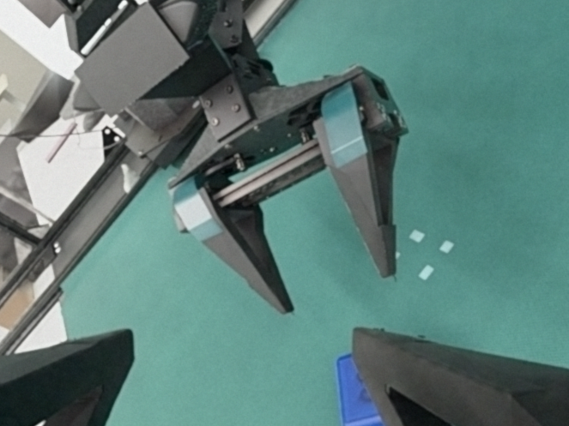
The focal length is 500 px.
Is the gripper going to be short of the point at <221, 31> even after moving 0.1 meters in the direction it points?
yes
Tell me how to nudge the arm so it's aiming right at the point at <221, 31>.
I'd say 0.012 meters to the left and 0.111 meters up.
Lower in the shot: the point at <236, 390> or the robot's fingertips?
The point at <236, 390> is lower in the shot.
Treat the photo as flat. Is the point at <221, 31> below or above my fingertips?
The point at <221, 31> appears above the fingertips in the photo.
